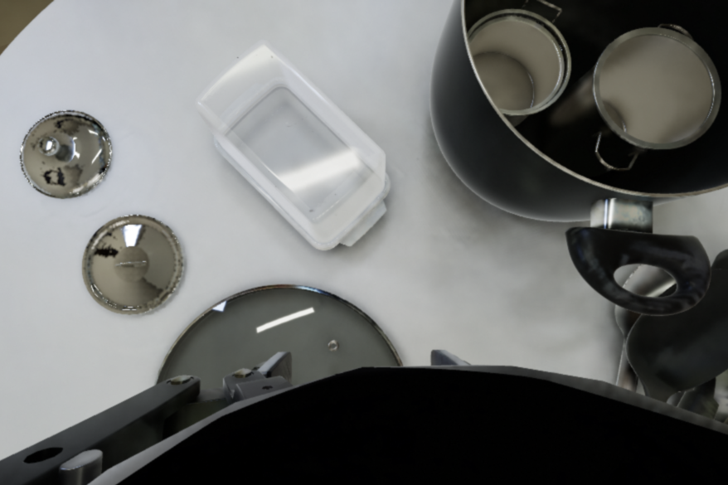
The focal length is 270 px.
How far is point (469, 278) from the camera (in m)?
0.27
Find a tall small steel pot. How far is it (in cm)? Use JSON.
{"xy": [657, 101], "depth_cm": 24.3}
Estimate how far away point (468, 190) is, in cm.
27.3
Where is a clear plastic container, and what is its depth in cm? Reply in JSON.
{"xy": [277, 119], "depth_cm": 19.7}
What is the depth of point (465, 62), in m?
0.17
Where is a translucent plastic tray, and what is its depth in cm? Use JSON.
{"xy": [361, 220], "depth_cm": 25.0}
